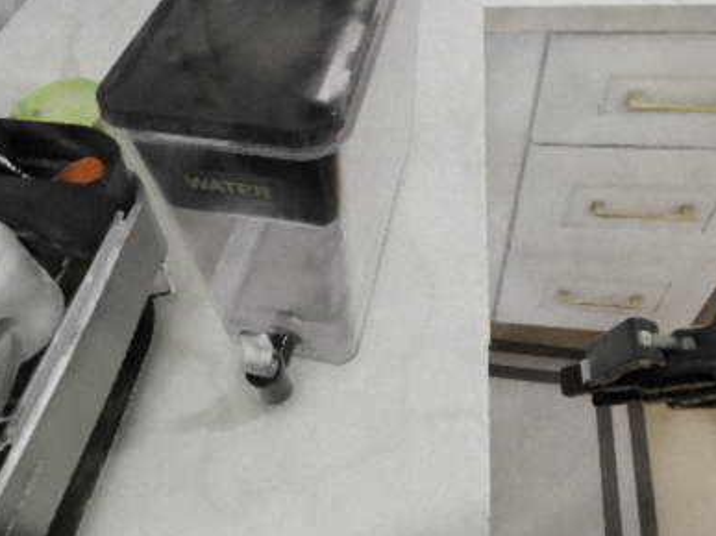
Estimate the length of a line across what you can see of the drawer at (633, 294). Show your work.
True size ≈ 37.5 cm
Endpoints: (501, 282), (706, 301)
Size in the image = √((706 - 501)² + (301 - 282)²) = 206 px
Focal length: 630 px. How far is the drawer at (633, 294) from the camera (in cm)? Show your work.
Depth = focal length · true size / size in the image = 630 · 37.5 / 206 = 114.7 cm
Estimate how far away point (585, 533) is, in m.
1.190
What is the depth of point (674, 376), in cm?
40.6
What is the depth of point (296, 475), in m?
0.434
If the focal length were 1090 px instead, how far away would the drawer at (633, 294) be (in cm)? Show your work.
Depth = focal length · true size / size in the image = 1090 · 37.5 / 206 = 198.4 cm
